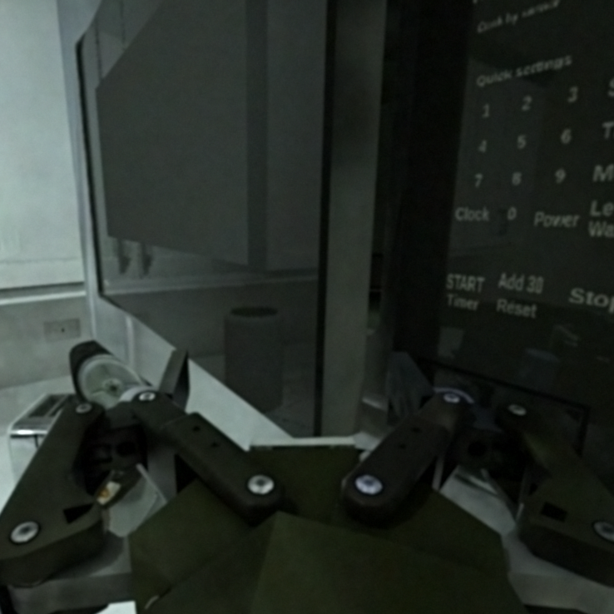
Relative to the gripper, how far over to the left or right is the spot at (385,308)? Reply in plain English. The arm's lateral step to align the jaws with the spot at (385,308) is 64 mm right.
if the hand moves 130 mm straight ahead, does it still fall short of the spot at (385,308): no
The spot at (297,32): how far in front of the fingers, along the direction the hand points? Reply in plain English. The spot at (297,32) lies ahead of the gripper tips, along the gripper axis, by 26 mm.
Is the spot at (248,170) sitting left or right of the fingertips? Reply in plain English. Measured against the claw, the spot at (248,170) lies left.
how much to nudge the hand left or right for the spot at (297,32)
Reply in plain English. Lining my fingers up with the spot at (297,32) takes a sideways move of 3 mm right.
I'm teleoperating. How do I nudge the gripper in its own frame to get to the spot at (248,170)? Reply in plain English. In the end effector's own frame, reaching the spot at (248,170) takes a move of 19 mm left, 81 mm up and 56 mm forward.
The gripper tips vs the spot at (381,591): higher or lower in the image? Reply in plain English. In the image, the gripper tips appear higher than the spot at (381,591).
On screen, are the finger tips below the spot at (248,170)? Yes.
